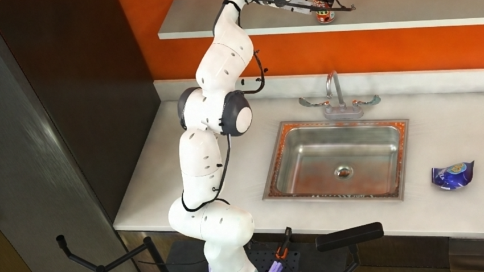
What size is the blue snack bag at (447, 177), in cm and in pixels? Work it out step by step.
True span ≈ 14.1 cm
Edge pixels: (431, 181), (473, 172)
Apparent span = √((473 − 431)² + (181 − 172)²) = 43 px
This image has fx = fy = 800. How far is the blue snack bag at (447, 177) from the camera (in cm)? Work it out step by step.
Distance = focal length × true span ÷ apparent span = 800 × 14.1 ÷ 43 = 262.3 cm
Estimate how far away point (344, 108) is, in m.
2.933
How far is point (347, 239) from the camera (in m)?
2.010
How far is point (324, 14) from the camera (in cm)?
253.7
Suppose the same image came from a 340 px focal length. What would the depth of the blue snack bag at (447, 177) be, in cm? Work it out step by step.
Distance = focal length × true span ÷ apparent span = 340 × 14.1 ÷ 43 = 111.5 cm
